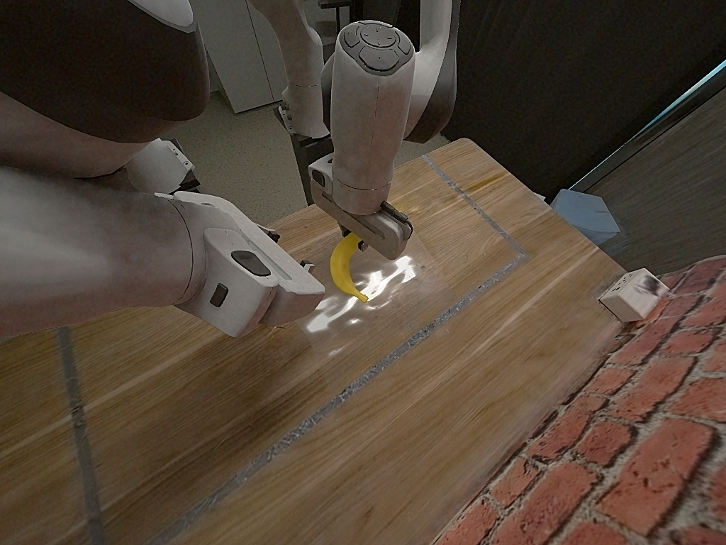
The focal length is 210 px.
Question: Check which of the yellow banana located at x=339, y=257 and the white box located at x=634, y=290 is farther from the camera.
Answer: white box

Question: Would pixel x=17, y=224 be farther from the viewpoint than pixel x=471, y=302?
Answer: No

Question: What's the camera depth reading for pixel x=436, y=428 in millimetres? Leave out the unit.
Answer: 427

